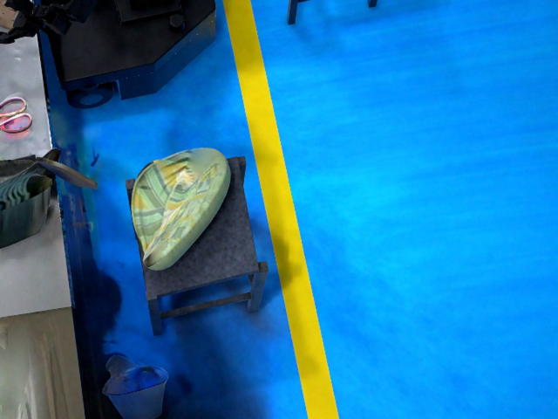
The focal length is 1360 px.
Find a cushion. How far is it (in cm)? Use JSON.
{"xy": [171, 196], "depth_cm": 432.7}
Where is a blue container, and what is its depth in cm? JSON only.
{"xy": [146, 382], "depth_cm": 413.8}
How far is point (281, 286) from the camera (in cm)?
477.7
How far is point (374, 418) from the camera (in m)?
4.63
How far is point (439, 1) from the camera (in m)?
5.20
